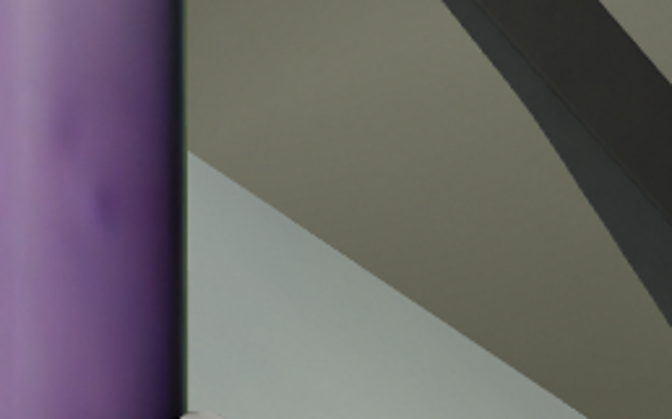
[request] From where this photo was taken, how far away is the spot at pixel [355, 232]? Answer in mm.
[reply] The spot at pixel [355, 232] sits about 600 mm away.
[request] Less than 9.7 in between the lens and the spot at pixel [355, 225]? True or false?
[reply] False.
